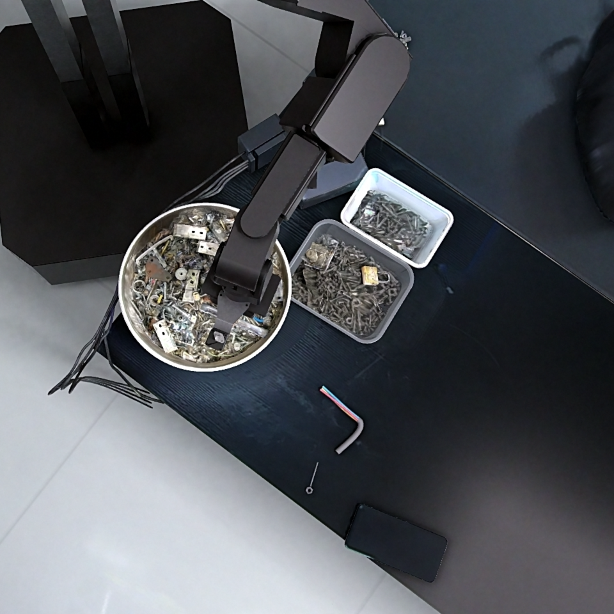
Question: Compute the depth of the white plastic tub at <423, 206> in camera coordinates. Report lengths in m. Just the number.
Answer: 1.46

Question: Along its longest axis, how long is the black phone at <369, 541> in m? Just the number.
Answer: 0.16

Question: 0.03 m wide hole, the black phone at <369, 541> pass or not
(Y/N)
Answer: N

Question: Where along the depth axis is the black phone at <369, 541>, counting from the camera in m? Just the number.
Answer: 1.39

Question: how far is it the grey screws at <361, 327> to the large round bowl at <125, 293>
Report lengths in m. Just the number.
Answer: 0.40

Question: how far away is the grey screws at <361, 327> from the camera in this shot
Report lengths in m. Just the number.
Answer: 1.46

